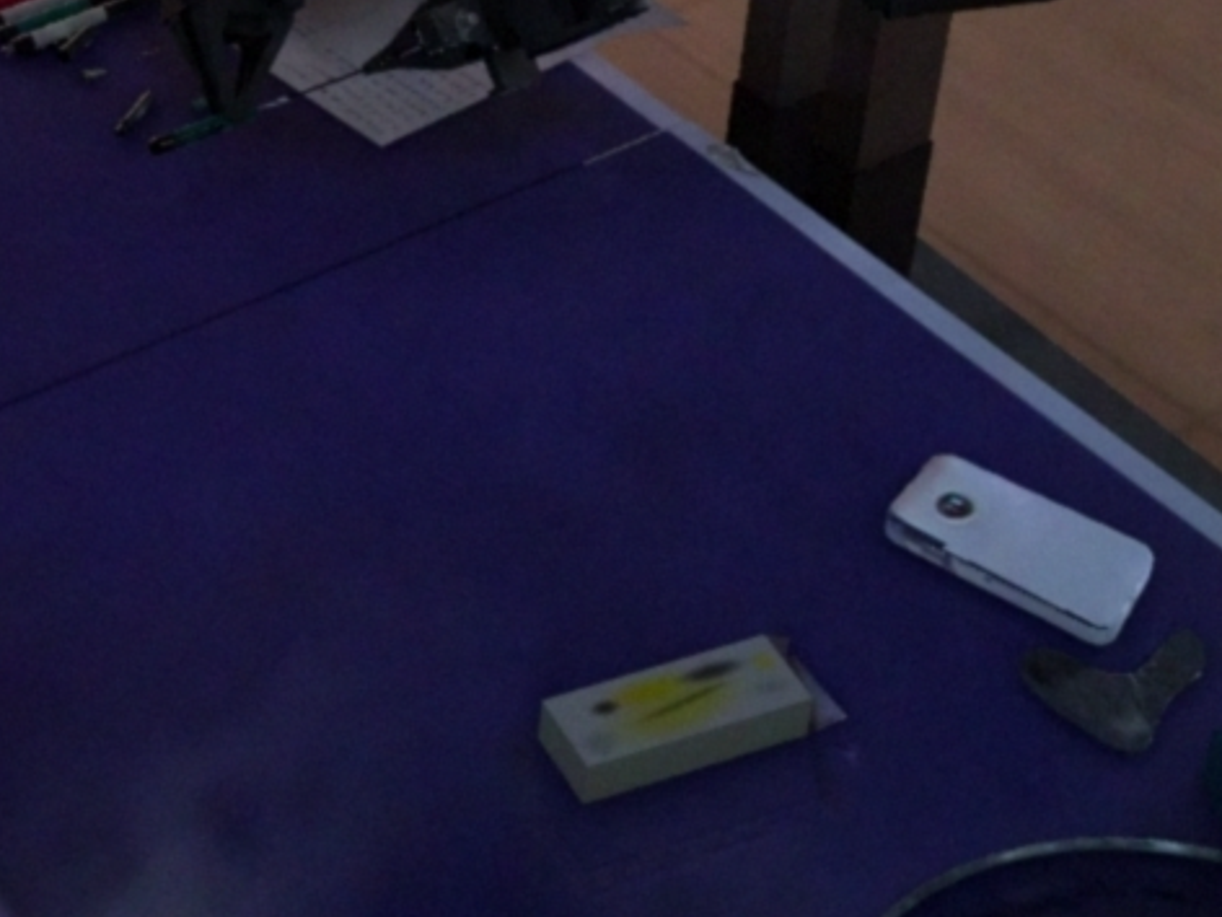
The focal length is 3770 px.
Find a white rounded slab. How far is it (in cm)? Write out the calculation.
Pixel: (1034, 566)
Opposite edges: (906, 487), (1133, 601)
Apparent span = sqrt((1133 - 906)**2 + (601 - 487)**2) = 254 px
Real span ~ 15.3 cm
Distance from the camera = focal length * real span / apparent span = 3770 * 15.3 / 254 = 227.1 cm
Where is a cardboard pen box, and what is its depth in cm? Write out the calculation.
Pixel: (612, 721)
Opposite edges: (672, 663), (704, 766)
Apparent span = sqrt((704 - 672)**2 + (766 - 663)**2) = 108 px
Real span ~ 6.1 cm
Distance from the camera = focal length * real span / apparent span = 3770 * 6.1 / 108 = 212.9 cm
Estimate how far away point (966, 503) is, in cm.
226.4
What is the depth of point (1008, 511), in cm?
226.1
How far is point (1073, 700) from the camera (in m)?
2.150
